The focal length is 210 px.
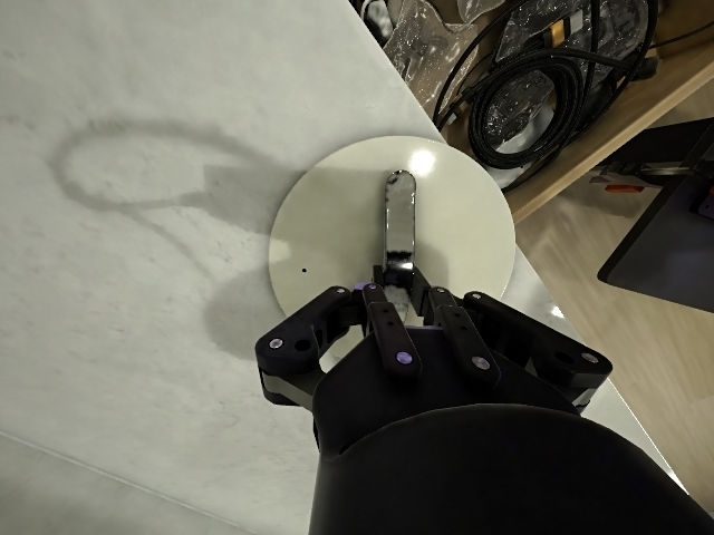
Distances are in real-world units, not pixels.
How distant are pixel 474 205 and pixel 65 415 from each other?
539 mm

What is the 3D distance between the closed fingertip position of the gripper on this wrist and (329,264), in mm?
55

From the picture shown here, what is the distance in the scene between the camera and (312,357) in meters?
0.077

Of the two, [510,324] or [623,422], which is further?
[623,422]

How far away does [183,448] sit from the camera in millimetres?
305

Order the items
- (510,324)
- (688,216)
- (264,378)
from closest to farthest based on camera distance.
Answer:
(264,378), (510,324), (688,216)

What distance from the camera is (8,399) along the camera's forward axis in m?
0.266

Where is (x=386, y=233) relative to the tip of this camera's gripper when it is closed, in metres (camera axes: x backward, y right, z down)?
(0.020, -0.009, -0.031)

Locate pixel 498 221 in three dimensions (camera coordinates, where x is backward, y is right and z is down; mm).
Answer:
(-168, 111, -36)

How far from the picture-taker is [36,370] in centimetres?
24.7

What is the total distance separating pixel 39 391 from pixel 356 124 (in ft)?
1.561

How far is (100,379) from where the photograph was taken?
253 mm

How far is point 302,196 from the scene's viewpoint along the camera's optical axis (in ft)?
0.528

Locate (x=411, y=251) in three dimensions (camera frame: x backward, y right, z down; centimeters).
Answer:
(-15.0, 3.8, -1.1)

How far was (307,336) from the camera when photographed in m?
0.085

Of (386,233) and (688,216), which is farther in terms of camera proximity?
(688,216)

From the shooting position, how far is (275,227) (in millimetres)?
170

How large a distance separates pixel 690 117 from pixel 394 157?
174.5cm

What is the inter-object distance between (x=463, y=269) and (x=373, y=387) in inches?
5.84

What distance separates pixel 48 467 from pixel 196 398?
264mm

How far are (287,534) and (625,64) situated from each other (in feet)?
2.912

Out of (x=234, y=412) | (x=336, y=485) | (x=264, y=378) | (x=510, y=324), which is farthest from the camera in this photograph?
(x=234, y=412)

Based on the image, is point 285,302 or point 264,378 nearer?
point 264,378

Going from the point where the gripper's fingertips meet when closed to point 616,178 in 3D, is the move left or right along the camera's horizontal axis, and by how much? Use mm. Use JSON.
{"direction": "right", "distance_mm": 497}

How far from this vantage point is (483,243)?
175mm

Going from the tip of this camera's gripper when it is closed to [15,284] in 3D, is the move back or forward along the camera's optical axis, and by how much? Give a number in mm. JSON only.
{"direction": "forward", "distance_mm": 34}

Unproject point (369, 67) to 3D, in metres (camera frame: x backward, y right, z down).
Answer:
(-0.142, 0.009, -0.134)
